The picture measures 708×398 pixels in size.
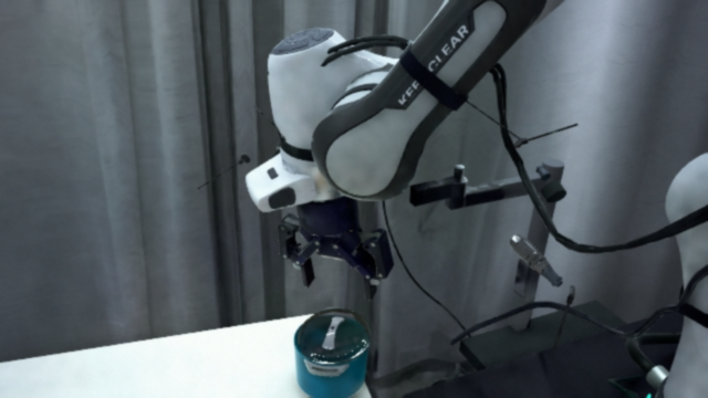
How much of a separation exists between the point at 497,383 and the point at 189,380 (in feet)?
1.531

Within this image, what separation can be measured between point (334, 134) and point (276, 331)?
1.943 ft

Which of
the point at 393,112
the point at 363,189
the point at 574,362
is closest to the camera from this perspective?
the point at 393,112

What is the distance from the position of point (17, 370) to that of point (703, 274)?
36.95 inches

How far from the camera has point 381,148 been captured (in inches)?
20.35

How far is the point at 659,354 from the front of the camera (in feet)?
3.148

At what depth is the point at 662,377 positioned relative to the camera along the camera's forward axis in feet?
2.430

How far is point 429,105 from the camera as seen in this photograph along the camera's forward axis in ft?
1.631

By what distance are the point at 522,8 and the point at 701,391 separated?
392 millimetres

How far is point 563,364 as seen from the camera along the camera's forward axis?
92.9 cm

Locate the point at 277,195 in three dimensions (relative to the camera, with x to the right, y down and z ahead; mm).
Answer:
(-84, -4, 655)

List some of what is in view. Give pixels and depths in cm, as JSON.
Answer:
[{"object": "teal pot", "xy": [335, 379], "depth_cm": 86.3}]

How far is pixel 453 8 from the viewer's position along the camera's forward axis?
461 mm

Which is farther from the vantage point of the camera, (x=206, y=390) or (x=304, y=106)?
(x=206, y=390)

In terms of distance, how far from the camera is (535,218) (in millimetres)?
936

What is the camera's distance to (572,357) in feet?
3.095

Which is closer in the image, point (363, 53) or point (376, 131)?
point (376, 131)

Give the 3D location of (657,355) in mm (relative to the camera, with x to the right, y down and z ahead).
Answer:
(486, 251, 957)
